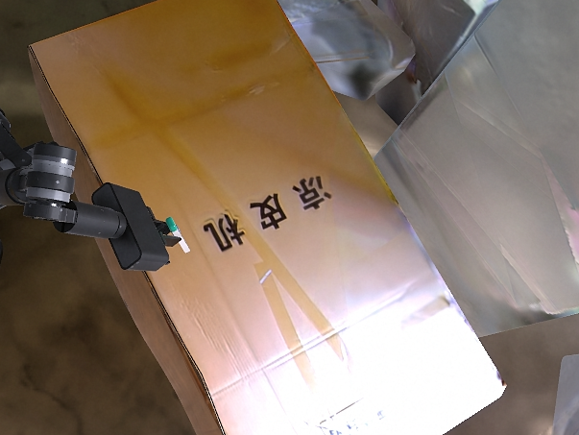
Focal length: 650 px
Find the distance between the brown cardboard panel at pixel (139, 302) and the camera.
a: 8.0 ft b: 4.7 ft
b
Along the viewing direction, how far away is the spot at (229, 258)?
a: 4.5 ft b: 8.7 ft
a
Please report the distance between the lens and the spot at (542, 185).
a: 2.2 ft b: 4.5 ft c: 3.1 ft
b
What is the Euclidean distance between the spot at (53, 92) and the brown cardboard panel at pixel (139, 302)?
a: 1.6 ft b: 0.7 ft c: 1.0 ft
a
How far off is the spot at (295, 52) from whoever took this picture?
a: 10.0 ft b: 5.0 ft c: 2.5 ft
b
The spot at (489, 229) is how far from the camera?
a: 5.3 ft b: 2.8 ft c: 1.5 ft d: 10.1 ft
a
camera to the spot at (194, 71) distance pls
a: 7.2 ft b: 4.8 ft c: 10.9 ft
b
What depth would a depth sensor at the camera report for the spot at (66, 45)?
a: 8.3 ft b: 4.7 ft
b
